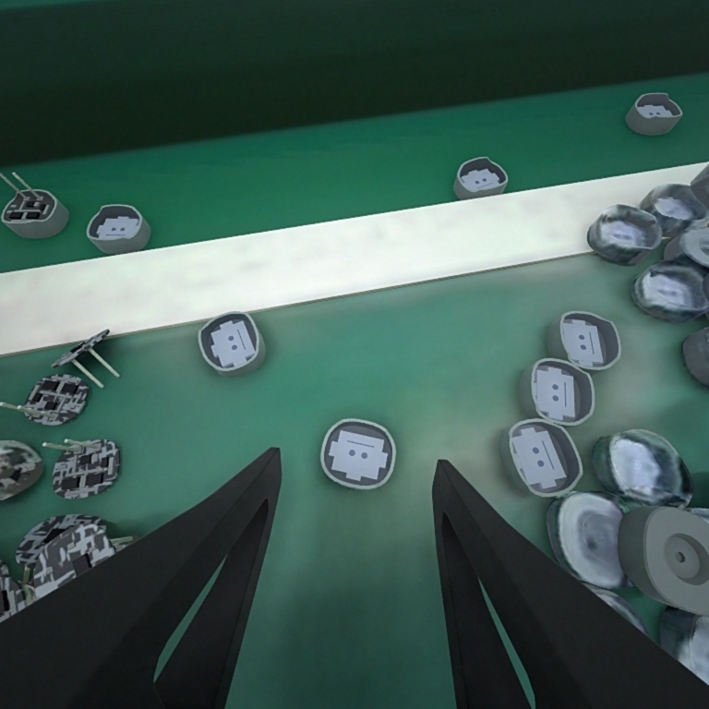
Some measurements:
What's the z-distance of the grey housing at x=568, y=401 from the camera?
14.4cm
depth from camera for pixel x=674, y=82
25.3cm
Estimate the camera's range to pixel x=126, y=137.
23.1cm
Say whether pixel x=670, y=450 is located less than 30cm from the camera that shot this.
yep
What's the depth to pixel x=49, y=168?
21.9cm
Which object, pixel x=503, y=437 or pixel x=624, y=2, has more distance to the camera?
pixel x=624, y=2
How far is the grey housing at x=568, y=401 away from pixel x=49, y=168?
32.6cm
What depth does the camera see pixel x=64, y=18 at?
29.0cm
